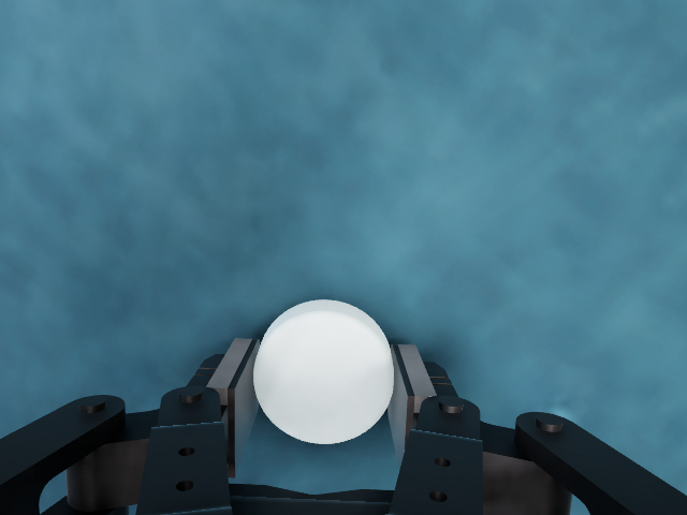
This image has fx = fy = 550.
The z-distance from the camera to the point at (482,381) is 6 inches.
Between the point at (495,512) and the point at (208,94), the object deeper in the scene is the point at (208,94).
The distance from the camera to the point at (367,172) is 6 inches.
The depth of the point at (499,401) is 6 inches.
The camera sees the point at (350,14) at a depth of 6 inches.
